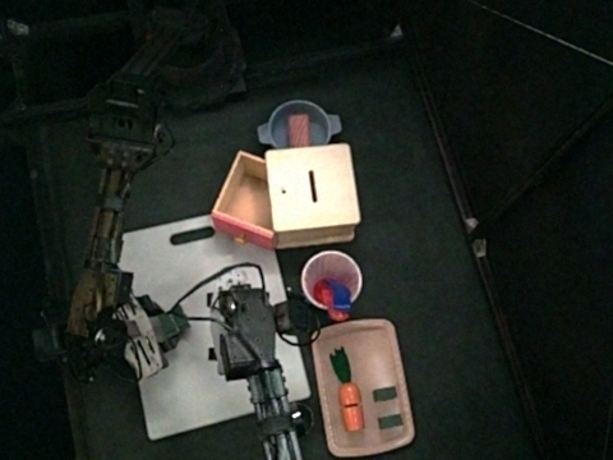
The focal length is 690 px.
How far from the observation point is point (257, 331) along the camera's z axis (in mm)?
858

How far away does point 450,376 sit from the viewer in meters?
1.217

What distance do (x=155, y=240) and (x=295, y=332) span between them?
0.379 metres

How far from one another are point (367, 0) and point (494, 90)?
47.4 cm

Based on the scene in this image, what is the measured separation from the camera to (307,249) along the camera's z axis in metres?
1.271

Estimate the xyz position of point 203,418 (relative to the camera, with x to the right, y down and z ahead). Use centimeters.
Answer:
(-17.2, 31.6, 117.1)

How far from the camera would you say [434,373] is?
1.217m

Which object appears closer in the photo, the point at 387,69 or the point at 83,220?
the point at 83,220

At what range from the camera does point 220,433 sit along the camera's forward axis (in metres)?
1.174

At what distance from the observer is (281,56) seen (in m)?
1.382

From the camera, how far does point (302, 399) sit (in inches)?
46.82

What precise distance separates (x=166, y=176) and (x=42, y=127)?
25.0cm

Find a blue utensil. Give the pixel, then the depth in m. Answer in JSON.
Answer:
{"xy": [339, 299], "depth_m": 1.092}

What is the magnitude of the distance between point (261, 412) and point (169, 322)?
412mm

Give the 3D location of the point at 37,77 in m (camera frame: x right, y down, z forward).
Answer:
(-0.510, -0.290, 1.345)

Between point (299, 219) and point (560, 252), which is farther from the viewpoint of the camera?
point (299, 219)

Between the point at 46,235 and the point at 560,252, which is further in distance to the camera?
the point at 46,235

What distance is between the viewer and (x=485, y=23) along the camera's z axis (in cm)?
104.6

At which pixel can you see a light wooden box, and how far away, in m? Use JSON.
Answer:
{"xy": [303, 175], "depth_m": 1.190}
